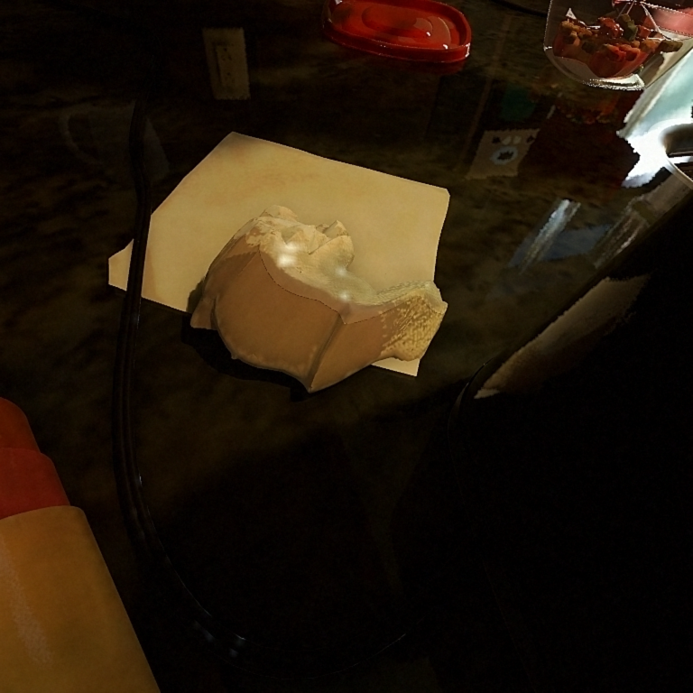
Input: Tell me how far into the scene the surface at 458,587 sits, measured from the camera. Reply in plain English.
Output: Relative to the camera, the surface at 458,587 sits at a depth of 127 millimetres.
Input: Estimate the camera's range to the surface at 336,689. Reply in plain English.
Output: The surface at 336,689 sits 110 millimetres from the camera.
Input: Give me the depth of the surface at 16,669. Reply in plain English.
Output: In this image, the depth of the surface at 16,669 is roughly 64 millimetres.
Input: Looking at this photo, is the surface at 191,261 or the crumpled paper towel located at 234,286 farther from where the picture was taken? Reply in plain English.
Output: Between the surface at 191,261 and the crumpled paper towel located at 234,286, the one lying at greater depth is the surface at 191,261.
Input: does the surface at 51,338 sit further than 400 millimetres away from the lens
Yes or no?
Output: No.
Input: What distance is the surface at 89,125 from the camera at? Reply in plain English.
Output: The camera is separated from the surface at 89,125 by 248 millimetres.
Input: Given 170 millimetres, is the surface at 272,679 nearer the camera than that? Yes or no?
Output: Yes.
